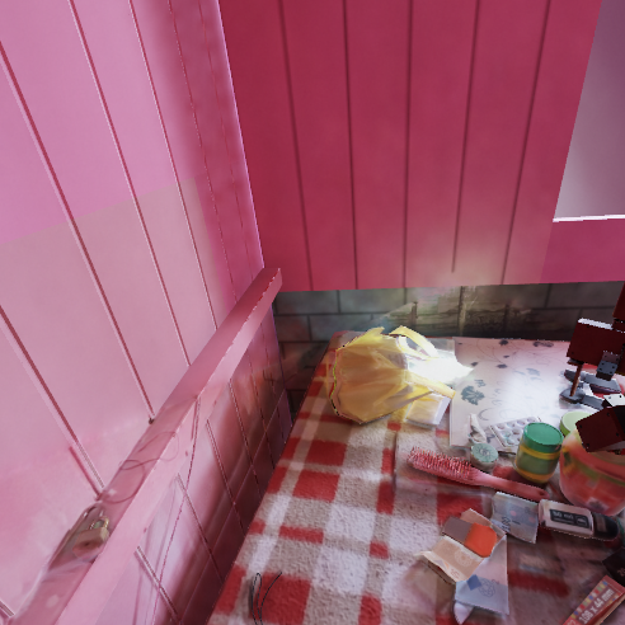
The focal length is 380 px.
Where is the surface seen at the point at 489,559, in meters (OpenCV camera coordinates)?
(0.261, 0.365, 0.512)

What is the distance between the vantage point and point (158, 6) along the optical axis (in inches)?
26.39

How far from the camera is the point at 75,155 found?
46.8 centimetres

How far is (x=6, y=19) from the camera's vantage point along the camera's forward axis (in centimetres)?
39.8

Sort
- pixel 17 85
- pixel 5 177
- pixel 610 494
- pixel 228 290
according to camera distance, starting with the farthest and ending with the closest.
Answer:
pixel 228 290 > pixel 610 494 > pixel 17 85 > pixel 5 177

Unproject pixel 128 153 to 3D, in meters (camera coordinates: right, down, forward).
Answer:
(-0.253, -0.216, 0.568)

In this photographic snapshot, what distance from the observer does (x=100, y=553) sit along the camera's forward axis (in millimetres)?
379

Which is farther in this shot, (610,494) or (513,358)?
(513,358)

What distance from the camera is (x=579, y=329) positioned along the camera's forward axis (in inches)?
27.90

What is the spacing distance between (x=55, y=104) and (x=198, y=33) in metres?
0.490

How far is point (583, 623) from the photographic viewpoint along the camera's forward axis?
16.62 inches

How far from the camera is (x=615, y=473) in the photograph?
0.504m

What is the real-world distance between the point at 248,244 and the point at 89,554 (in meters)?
0.793

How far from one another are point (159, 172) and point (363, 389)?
537 mm

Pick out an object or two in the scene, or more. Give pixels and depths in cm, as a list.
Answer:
- yellow plastic bag (357, 386): 79.3 cm
- beige banknote (460, 569): 50.0 cm
- pink hairbrush (446, 466): 64.7 cm

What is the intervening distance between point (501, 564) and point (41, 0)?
0.881 metres

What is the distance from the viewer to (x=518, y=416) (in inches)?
30.07

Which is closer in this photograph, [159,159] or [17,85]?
[17,85]
